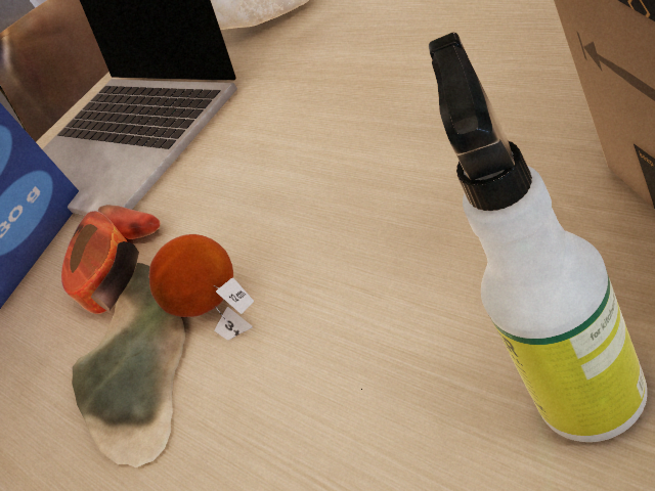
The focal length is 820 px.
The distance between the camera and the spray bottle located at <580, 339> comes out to 42.0 centimetres.
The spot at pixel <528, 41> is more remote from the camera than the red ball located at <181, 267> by 10.7 centimetres.
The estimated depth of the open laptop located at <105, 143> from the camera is 103.5 centimetres.
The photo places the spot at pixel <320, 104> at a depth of 88.8 centimetres.
